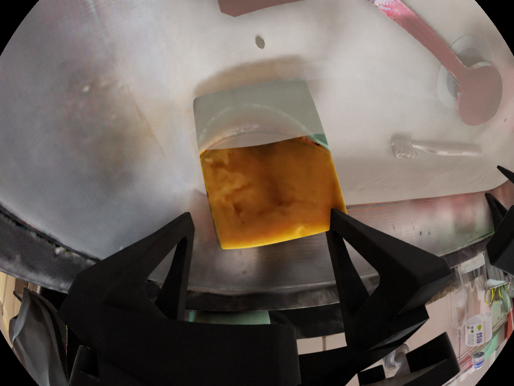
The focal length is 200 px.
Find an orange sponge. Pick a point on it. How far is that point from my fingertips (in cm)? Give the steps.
Where the fingertips would meet: at (258, 218), depth ~ 11.8 cm
Orange sponge: at (245, 212), depth ~ 11.5 cm
Forward = object depth - fingertip depth = 11.5 - 11.8 = -0.3 cm
Right of the fingertips ~ -0.8 cm
Down from the fingertips ~ -0.4 cm
Total distance = sqrt(forward**2 + right**2 + down**2) = sqrt((-0.3)**2 + (-0.8)**2 + (-0.4)**2) = 0.9 cm
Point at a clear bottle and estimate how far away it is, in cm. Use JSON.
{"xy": [467, 272], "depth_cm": 18.9}
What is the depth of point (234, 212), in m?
0.115
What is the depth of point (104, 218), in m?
0.079
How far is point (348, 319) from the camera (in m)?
0.080
